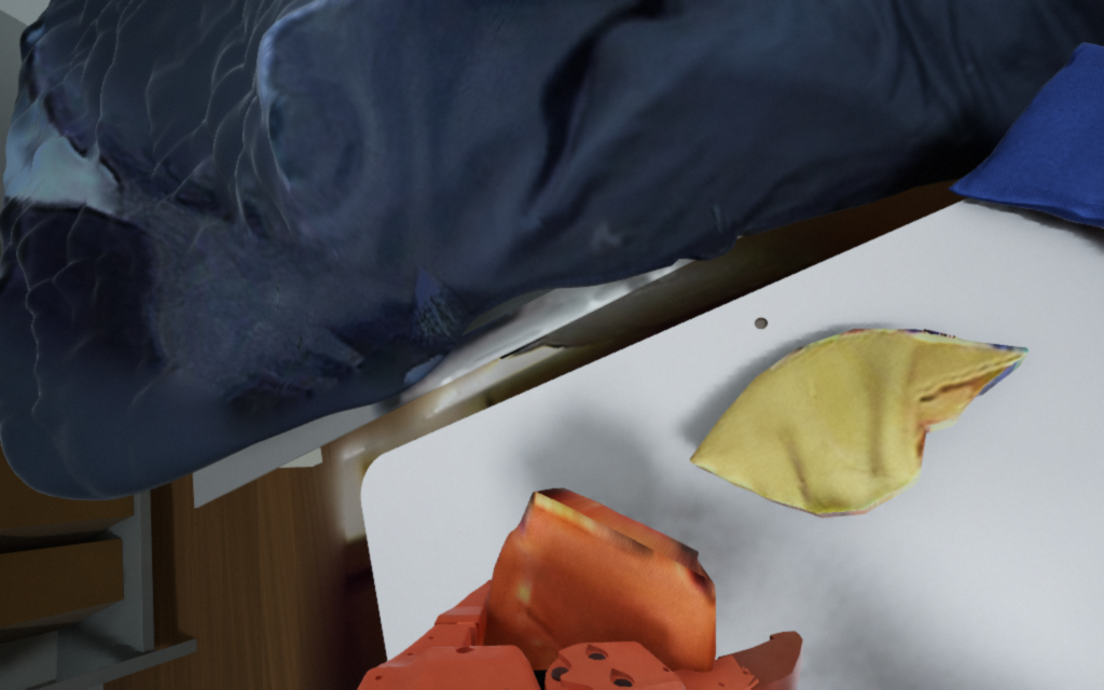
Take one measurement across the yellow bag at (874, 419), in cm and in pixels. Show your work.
Real size ≈ 7.6 cm
Edges: (794, 349), (922, 461)
Size in pixels = √((922 - 794)² + (461 - 349)²) = 170 px
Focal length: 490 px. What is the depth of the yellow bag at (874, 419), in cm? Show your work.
Distance = focal length × real size / size in pixels = 490 × 7.6 / 170 = 21.9 cm
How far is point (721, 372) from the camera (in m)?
0.294
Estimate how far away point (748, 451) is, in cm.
22.2
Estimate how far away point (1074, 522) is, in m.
0.221
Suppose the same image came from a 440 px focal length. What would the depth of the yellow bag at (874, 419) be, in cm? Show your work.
Distance = focal length × real size / size in pixels = 440 × 7.6 / 170 = 19.7 cm
